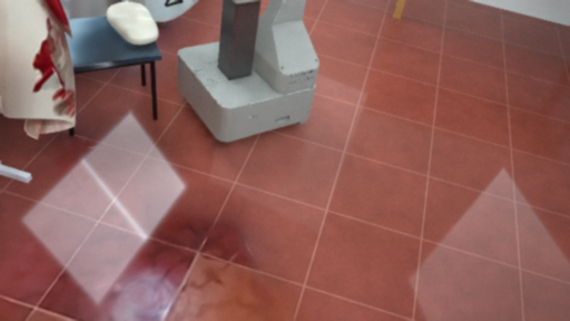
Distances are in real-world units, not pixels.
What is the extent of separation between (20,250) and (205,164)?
0.806 m

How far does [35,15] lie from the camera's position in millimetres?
1592

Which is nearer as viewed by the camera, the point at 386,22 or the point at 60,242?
the point at 60,242

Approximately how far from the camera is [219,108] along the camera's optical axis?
7.771ft

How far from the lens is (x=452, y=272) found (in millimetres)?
2194

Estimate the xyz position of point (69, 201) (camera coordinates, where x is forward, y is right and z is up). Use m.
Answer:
(2.173, -0.835, -0.158)

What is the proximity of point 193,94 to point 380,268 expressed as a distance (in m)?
1.144

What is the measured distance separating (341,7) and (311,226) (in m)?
2.022

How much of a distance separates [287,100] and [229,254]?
2.556 ft

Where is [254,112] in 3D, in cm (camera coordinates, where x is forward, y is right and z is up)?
(244.3, -13.3, 21.1)

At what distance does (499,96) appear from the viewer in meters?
3.231

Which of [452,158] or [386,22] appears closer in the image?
[452,158]

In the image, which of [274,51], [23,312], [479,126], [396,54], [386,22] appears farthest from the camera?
[386,22]

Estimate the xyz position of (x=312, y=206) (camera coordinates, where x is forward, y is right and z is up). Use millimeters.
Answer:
(2347, 114, -193)

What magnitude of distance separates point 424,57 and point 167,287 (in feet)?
7.319

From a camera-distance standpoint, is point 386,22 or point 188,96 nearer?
point 188,96

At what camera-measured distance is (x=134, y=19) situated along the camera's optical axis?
2440 mm

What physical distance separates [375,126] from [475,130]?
1.810ft

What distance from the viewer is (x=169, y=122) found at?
2.618 metres

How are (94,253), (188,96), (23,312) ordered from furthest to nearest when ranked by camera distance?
(188,96), (94,253), (23,312)

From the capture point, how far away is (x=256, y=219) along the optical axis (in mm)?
2249

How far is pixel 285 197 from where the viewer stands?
236.2 centimetres

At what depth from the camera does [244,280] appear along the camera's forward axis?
2.020 metres
